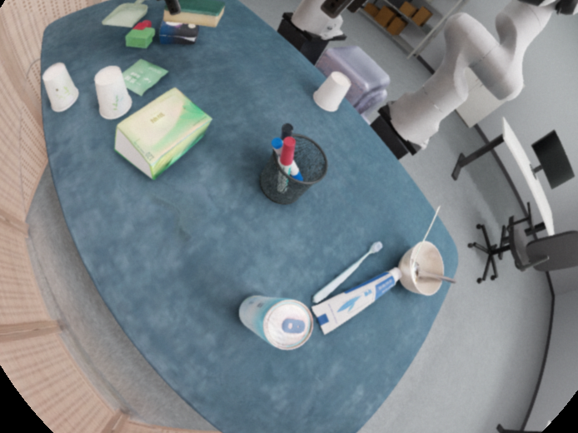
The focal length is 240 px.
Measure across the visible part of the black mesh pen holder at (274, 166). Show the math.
Actual span ≈ 12.7 cm
Edge pixels: (263, 193), (319, 146)
Apparent span = sqrt((319 - 263)^2 + (193 - 146)^2) = 73 px
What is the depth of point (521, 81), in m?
0.346
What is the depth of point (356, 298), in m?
0.376
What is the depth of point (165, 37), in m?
0.446
